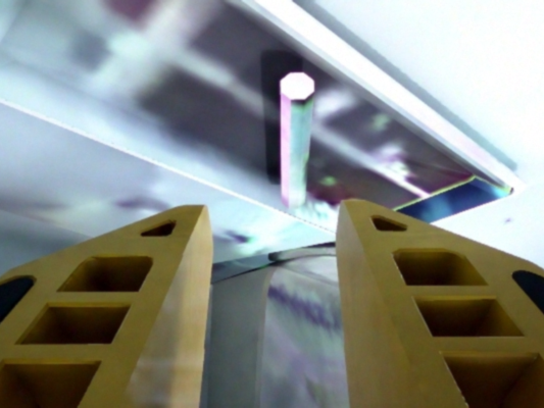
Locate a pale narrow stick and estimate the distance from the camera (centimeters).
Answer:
[293, 191], 14.8 centimeters

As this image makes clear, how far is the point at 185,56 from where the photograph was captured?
0.364 feet

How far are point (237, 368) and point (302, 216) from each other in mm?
98

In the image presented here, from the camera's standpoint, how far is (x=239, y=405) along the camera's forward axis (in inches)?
8.89

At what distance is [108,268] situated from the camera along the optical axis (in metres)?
0.080

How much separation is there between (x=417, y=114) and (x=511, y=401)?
0.075m

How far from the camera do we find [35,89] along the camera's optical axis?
0.116 m

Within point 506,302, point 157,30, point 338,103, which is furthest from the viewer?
point 338,103

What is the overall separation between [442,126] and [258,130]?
0.047 metres

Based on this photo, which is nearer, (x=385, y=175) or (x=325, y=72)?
(x=325, y=72)

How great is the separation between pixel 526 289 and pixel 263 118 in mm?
81

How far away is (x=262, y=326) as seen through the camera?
0.774ft

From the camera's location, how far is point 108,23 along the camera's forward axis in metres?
0.103

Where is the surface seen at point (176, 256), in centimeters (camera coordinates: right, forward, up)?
(-1.5, 7.8, -0.8)

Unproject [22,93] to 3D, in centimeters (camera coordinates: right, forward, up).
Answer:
(-5.7, 11.6, 2.5)

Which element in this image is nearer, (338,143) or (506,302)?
(506,302)

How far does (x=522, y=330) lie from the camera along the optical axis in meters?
0.060

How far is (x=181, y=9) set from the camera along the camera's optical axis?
9.9 centimetres
